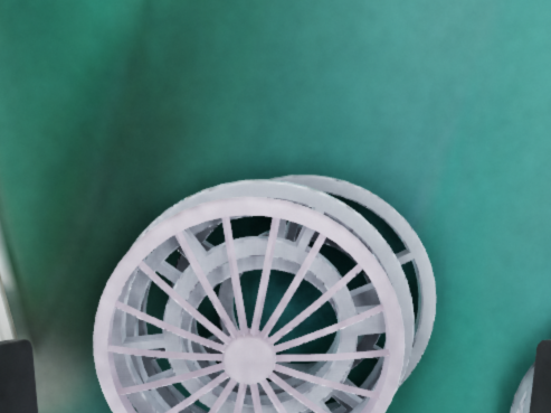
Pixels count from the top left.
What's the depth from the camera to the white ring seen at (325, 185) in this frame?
9.6 cm
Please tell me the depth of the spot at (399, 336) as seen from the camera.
8.6 cm
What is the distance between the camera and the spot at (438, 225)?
10.4 cm
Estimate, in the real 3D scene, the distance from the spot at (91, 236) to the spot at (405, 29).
7.3 cm
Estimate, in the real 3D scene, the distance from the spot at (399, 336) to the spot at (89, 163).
6.5 cm
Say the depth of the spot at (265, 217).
10.2 cm
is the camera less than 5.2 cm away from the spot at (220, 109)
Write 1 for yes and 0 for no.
0
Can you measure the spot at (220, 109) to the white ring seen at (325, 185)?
2.5 cm
